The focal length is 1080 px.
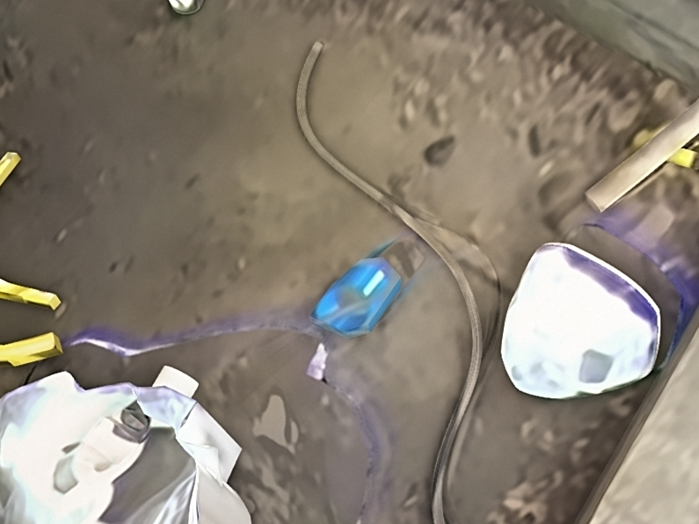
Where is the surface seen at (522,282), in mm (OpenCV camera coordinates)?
(154, 18, 951)

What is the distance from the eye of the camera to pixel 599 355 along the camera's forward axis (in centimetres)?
93.1

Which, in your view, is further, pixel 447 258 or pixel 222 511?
pixel 447 258

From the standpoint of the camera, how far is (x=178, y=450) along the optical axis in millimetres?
941

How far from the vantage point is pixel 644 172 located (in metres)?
0.991

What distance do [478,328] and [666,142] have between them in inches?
9.78

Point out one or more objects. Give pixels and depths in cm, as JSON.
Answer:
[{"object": "grey cable", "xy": [305, 126], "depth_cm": 105.7}, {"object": "long pipe", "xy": [694, 120], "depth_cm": 98.0}, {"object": "white plastic bag", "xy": [107, 454], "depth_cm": 92.6}]

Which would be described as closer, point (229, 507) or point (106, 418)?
point (229, 507)

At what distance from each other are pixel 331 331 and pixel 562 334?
208 millimetres

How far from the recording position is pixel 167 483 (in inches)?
36.31

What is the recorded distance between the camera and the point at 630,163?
991 mm

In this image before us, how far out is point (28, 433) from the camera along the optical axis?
0.935 m

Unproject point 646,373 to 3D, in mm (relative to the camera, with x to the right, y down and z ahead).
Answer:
(261, 98, 934)

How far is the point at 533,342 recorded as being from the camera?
934 millimetres

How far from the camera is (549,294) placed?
0.938 meters

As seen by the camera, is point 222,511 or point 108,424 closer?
point 222,511

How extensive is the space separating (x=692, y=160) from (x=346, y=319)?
14.34 inches
